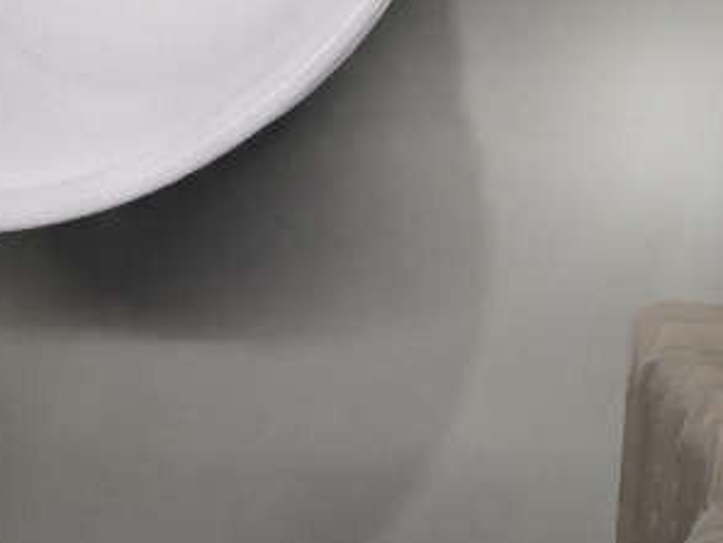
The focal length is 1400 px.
Query: Need to know if pixel (264, 66) is further from the camera than pixel (101, 183). Write 1 for yes and 0 for no.
Result: 1
Query: Could you estimate how far pixel (305, 59) is from the camera?
Result: Pixel (305, 59) appears at a camera distance of 6.1 in.
Query: Please compare pixel (6, 217) and pixel (83, 98) and say which is nearer to the camera.
Result: Weighing pixel (6, 217) against pixel (83, 98) for camera distance, the nearer is pixel (6, 217).
Query: So which is further, pixel (47, 76) or pixel (54, 217)?
Result: When pixel (47, 76) and pixel (54, 217) are compared by camera distance, the farther is pixel (47, 76).
Query: What is the Euclidean distance between pixel (101, 183) and pixel (264, 66)?
Result: Straight-line distance, pixel (101, 183) to pixel (264, 66): 2.1 in.
Query: Compute the norm of the vector from pixel (6, 217) to pixel (47, 76).
Result: The actual distance between pixel (6, 217) and pixel (47, 76) is close to 2.6 in.
Query: how far between pixel (83, 98) and pixel (54, 217)
Result: The 3D distance between pixel (83, 98) and pixel (54, 217) comes to 2.4 in.
